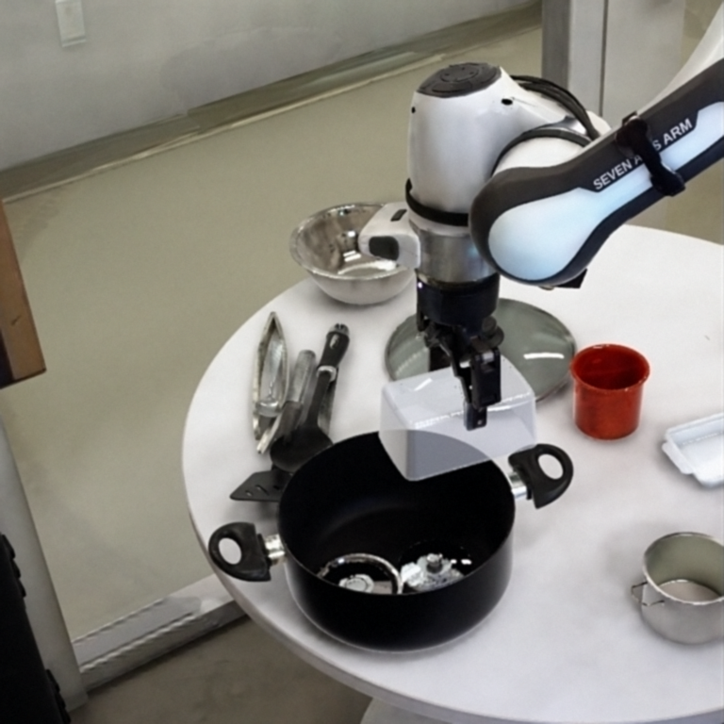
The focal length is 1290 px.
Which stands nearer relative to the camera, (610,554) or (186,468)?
(610,554)

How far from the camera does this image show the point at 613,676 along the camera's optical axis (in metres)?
1.264

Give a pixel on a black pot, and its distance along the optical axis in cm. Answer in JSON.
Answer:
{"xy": [325, 508], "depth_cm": 143.8}

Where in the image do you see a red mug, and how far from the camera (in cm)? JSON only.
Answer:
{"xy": [611, 371], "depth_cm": 156.8}

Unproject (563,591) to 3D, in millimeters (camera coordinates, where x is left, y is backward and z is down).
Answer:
(-211, -1355, 240)

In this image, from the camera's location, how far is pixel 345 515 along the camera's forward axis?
57.13 inches

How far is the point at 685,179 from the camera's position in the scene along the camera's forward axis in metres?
0.946

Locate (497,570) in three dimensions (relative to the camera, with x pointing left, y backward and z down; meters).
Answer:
(-0.133, -1.275, 0.206)

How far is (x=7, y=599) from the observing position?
4.937 ft

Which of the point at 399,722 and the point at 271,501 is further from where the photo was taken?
the point at 399,722

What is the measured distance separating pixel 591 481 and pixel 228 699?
948 mm

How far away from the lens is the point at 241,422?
1.609m

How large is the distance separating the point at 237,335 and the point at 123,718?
2.561ft

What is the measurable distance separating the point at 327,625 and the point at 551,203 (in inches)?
20.66

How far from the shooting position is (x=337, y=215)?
6.094 ft

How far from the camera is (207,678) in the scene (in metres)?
2.212

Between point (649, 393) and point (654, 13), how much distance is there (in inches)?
31.23

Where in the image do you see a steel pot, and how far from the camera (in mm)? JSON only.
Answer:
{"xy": [674, 587], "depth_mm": 1347}

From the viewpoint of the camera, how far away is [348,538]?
1432 millimetres

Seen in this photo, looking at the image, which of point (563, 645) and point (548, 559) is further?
point (548, 559)
